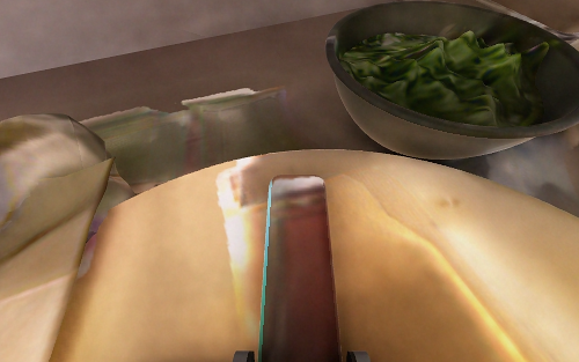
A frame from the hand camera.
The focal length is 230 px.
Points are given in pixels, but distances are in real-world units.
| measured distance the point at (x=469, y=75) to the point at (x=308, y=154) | 188 mm |
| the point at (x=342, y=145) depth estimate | 258 mm |
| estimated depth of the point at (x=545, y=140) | 257 mm |
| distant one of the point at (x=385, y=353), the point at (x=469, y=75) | the point at (x=469, y=75) |
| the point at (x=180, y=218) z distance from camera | 155 mm |
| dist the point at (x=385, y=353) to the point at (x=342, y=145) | 193 mm |
